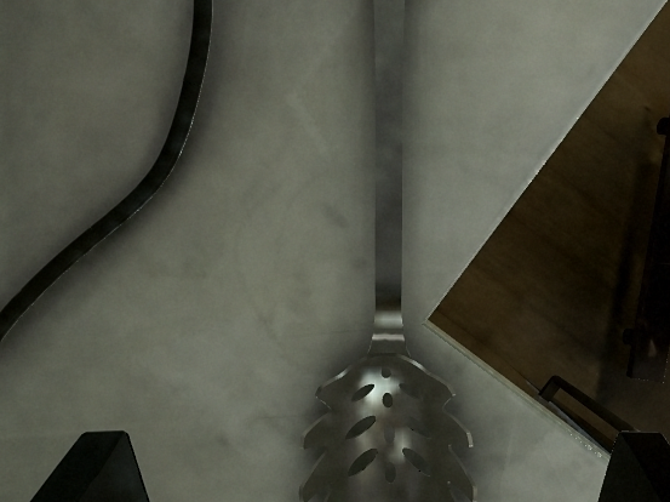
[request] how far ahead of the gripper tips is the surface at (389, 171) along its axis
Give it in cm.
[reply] 9.3 cm
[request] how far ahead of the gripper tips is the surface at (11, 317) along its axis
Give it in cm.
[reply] 8.5 cm
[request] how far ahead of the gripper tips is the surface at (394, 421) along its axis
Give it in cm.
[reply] 7.6 cm
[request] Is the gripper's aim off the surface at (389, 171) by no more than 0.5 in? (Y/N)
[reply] N
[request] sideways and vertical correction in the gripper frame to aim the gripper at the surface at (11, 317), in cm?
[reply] left by 14.2 cm, down by 2.8 cm
